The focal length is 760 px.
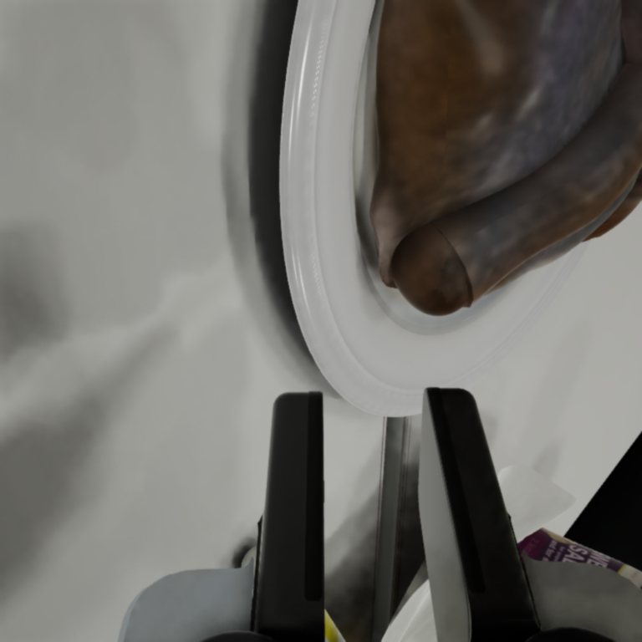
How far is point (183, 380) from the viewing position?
14.9 cm

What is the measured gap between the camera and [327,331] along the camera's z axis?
0.523ft

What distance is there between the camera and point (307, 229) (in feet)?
0.46

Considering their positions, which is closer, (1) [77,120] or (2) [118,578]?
(1) [77,120]

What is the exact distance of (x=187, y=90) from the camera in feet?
0.40

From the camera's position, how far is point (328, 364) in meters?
0.17

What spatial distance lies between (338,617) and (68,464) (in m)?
0.15

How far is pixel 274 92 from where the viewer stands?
0.14 m

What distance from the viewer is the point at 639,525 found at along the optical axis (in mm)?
698

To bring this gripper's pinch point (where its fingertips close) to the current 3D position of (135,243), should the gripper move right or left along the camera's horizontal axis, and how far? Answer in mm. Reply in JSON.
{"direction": "left", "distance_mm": 38}

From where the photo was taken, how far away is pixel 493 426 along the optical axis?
30.7cm

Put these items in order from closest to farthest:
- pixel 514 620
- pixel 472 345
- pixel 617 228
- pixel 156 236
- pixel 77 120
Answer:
pixel 514 620, pixel 77 120, pixel 156 236, pixel 472 345, pixel 617 228

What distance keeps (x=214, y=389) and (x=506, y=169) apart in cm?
7.6

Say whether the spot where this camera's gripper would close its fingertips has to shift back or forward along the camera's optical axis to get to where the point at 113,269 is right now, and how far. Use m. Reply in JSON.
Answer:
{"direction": "forward", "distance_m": 0.019}

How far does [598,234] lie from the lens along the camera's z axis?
243 mm

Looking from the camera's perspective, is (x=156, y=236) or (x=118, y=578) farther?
(x=118, y=578)

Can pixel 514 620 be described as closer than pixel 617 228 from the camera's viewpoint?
Yes

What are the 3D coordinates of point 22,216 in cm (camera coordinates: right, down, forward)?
(-4.2, -1.5, 10.8)

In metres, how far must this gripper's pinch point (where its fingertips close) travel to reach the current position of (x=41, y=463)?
0.06

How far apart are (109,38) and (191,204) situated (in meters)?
0.03

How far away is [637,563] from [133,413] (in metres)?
0.67

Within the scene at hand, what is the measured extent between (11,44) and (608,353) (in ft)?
1.21

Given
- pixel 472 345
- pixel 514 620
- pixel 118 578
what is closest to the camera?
pixel 514 620

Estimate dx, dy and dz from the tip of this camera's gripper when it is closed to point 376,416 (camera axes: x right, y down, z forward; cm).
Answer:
(0.9, 1.0, 11.6)

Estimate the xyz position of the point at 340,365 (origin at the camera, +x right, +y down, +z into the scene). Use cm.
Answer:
(0.4, 1.0, 16.9)

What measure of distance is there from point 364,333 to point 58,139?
0.288 ft

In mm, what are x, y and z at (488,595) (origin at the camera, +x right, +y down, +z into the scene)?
(16, 25, 71)
